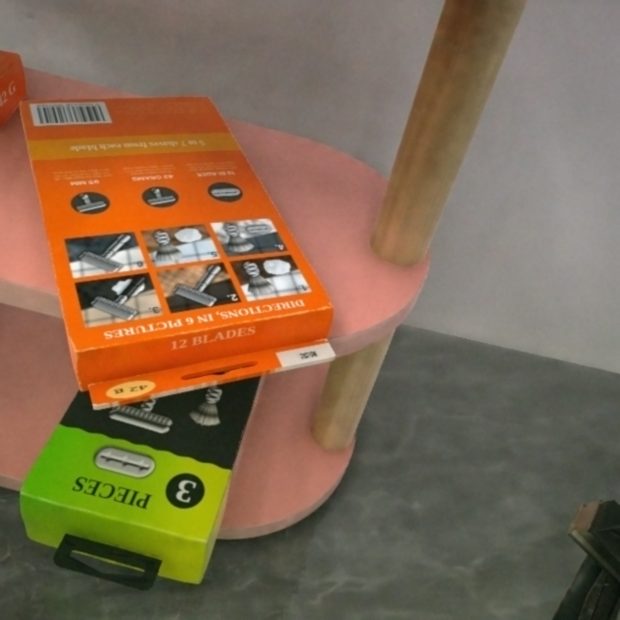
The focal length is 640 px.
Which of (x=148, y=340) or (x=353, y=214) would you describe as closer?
(x=148, y=340)

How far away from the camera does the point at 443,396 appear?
0.525 m

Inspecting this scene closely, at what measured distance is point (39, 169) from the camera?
28.4 cm

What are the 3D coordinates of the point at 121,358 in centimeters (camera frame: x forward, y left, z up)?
(22.7, 6.7, -1.8)

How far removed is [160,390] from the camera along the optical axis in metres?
0.232

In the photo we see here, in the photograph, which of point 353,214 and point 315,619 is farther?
point 315,619

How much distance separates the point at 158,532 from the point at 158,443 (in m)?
0.051

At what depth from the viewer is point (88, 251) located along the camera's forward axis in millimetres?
252

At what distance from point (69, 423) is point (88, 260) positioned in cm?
13.9

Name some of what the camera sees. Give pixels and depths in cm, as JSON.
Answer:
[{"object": "orange shaving razor pack", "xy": [184, 244], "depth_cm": 26.5}]

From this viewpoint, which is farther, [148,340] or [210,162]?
[210,162]

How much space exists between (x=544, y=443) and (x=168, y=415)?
309mm

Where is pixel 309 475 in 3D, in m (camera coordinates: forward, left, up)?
(0.416, 0.000, -0.108)

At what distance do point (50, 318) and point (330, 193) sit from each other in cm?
24.4

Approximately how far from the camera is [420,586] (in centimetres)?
40.7

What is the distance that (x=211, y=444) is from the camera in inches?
14.09

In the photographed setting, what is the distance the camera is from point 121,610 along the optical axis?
364mm

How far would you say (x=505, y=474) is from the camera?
48.1 cm
